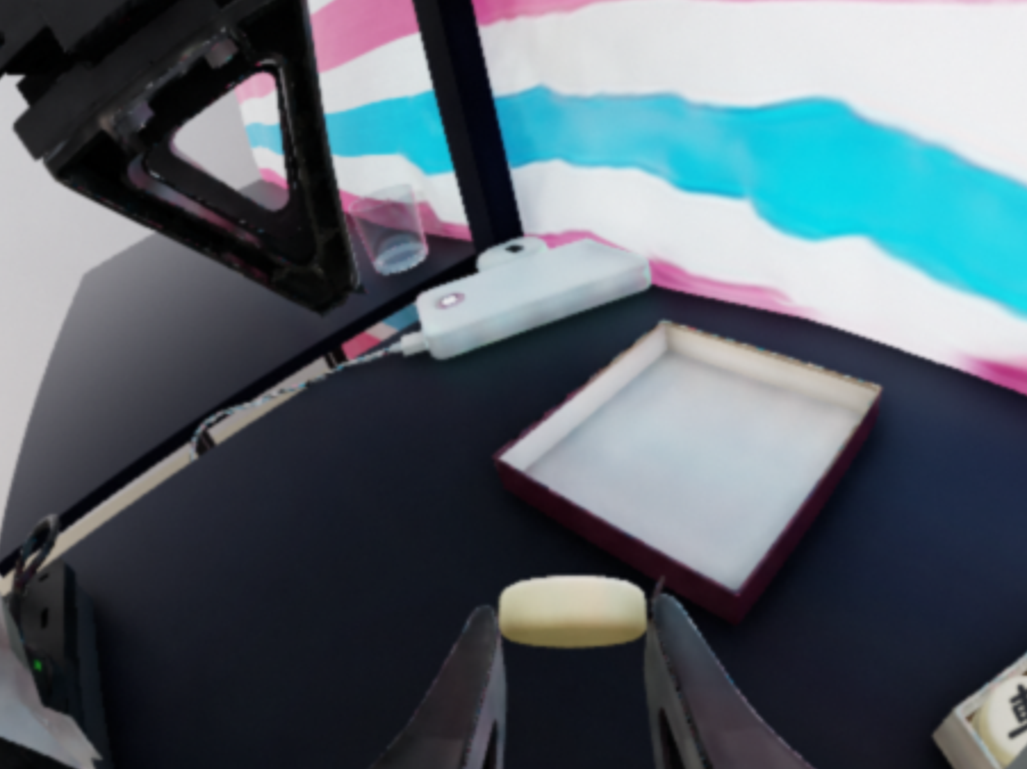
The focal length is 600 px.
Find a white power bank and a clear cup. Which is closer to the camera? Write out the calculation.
White power bank: at (497, 294), depth ≈ 38.2 cm
Clear cup: at (399, 233), depth ≈ 50.3 cm
Compare the depths: 38.2 < 50.3
Closer to the camera: white power bank
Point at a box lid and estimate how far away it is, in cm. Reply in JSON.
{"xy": [656, 476], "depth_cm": 25.0}
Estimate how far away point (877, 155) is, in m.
0.223
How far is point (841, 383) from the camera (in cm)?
25.3
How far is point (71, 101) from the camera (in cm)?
7.6
